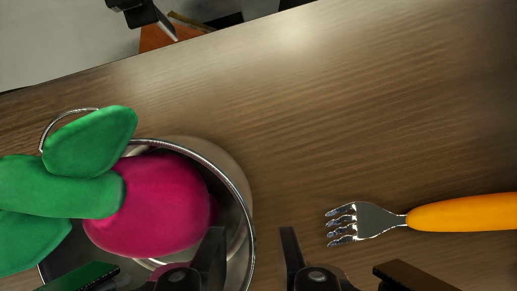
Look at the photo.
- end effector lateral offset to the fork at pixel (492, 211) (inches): right by 5.4
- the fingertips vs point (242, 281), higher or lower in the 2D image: higher
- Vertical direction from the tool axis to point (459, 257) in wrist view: down
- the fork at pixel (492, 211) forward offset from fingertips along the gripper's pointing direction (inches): 2.1
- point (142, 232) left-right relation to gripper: left
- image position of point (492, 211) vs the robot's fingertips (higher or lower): higher
